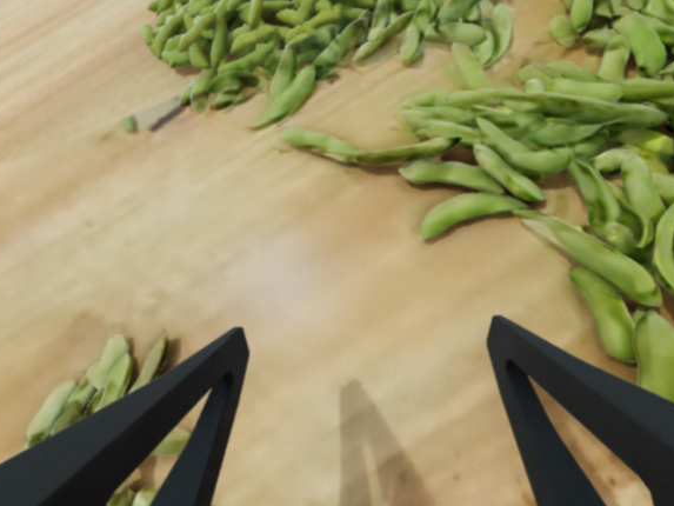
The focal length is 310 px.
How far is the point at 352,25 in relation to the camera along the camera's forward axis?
0.720 feet

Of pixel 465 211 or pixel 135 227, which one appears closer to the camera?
pixel 465 211

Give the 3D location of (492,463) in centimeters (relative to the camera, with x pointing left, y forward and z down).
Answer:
(-6.8, 12.8, 9.1)

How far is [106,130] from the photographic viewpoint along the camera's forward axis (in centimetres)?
27.6

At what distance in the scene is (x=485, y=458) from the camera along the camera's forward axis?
12.9 centimetres

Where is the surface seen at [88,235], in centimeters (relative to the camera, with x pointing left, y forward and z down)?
(17.8, 23.6, -1.3)

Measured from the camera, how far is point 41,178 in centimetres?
27.4

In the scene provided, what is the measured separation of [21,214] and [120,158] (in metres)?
0.09

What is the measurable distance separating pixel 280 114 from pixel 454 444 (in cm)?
22.7

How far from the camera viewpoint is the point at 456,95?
182 millimetres

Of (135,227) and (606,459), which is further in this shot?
(135,227)

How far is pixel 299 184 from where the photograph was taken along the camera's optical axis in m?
0.21

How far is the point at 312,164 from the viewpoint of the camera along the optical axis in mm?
209

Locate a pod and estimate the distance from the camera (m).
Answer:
[478,200], 0.161 m

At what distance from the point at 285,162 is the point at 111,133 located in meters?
0.17

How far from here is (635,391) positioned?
2.24 inches

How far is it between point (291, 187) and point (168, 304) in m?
0.11

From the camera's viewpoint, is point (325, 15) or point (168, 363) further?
point (325, 15)
